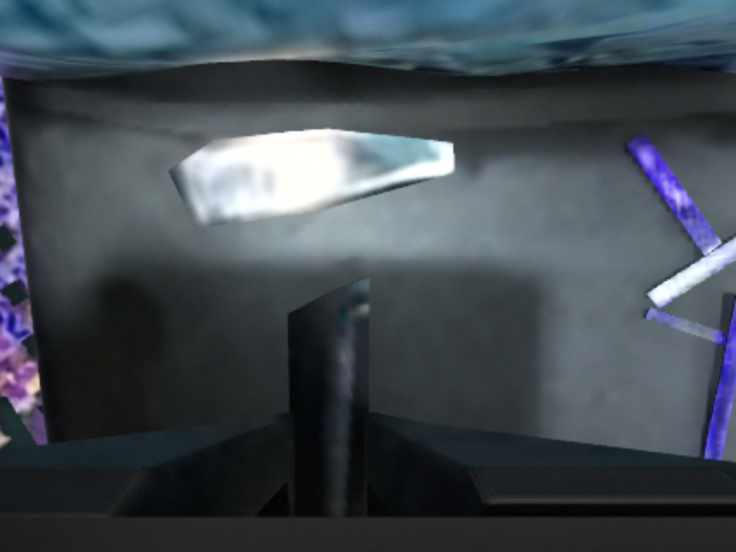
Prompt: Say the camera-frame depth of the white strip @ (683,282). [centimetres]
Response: The range from the camera to the white strip @ (683,282) is 14.2 centimetres.

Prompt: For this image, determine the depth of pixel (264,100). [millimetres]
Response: The range from the camera to pixel (264,100) is 132 millimetres.

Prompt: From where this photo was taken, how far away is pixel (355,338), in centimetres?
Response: Along the camera's viewing axis, pixel (355,338) is 10.4 centimetres out.

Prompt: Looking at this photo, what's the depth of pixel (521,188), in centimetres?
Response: The range from the camera to pixel (521,188) is 13.9 centimetres.

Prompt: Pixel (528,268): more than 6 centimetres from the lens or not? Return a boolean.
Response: True

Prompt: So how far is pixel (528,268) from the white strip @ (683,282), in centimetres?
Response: The distance of pixel (528,268) from the white strip @ (683,282) is about 3.5 centimetres.

